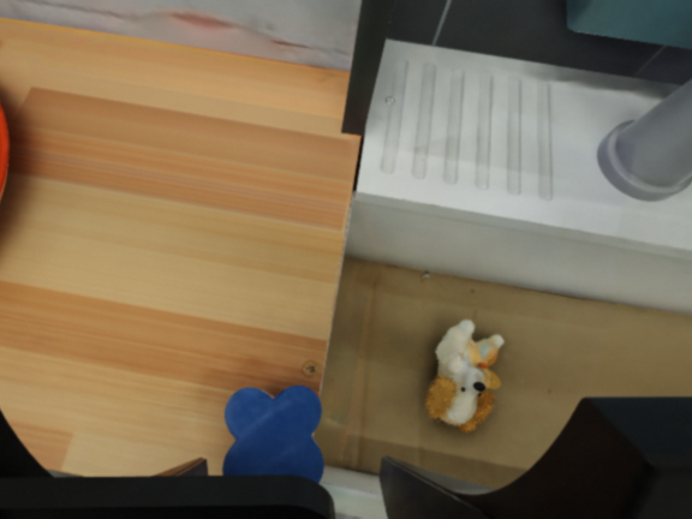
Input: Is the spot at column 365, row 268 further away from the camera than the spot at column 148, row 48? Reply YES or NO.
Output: YES
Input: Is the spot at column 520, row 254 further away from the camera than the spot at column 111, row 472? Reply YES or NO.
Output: YES
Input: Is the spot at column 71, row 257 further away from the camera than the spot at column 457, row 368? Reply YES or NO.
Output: NO
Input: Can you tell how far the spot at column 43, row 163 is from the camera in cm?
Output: Approx. 21.3cm
